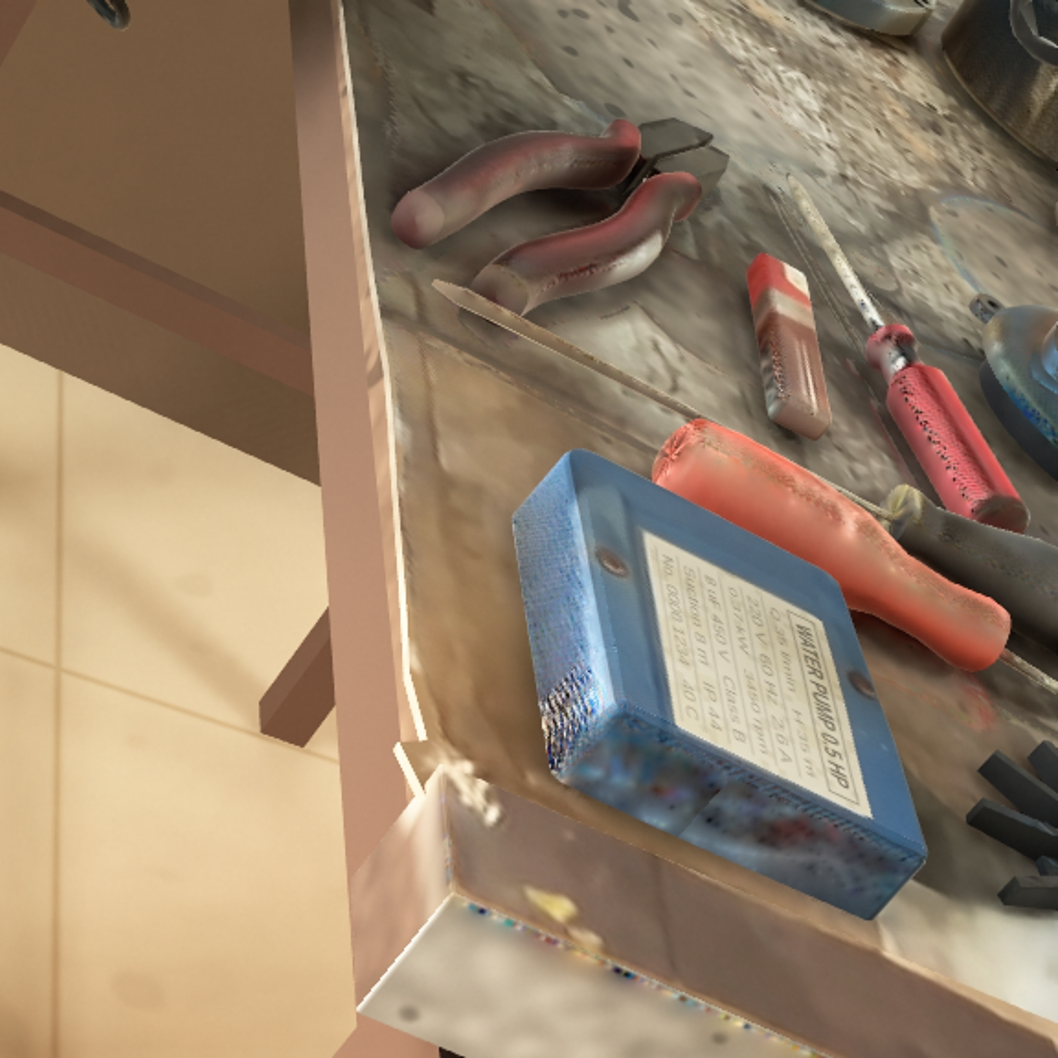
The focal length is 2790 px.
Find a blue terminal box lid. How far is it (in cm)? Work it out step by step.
Pixel: (750, 645)
Endpoints: (522, 589), (907, 781)
Span in the image = √((907 − 522)² + (781 − 589)²) = 430 px
Physical span ≈ 9.5 cm
Distance from the camera = focal length × physical span ÷ span in the image = 2790 × 9.5 ÷ 430 = 61.6 cm
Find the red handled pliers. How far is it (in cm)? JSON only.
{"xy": [619, 248], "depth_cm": 76.7}
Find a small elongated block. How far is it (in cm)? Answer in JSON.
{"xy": [809, 416], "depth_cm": 77.2}
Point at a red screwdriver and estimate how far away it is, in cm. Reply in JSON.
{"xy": [911, 395], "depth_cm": 81.2}
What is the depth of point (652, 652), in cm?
59.6
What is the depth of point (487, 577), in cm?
63.1
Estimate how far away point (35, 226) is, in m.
1.768
